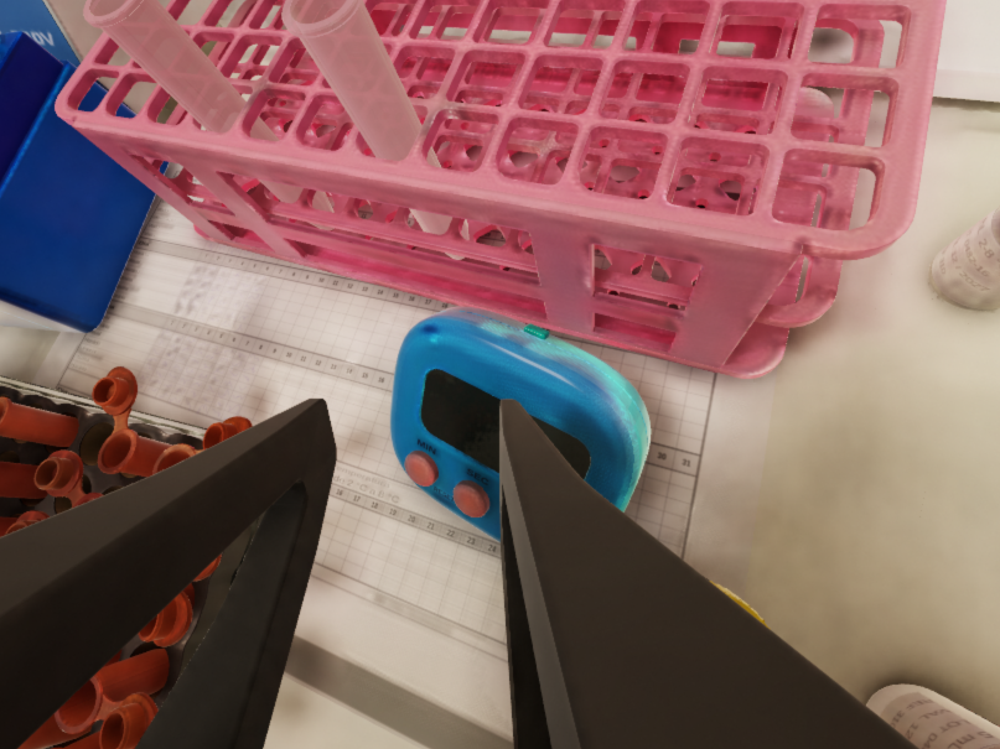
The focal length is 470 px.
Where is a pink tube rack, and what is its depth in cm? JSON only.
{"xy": [729, 100], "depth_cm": 17.2}
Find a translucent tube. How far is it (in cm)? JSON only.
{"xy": [330, 5], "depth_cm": 9.6}
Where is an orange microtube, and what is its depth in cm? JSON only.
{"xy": [15, 424], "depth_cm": 15.0}
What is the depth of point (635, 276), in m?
0.126
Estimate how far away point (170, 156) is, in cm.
14.7
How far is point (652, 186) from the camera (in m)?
0.167
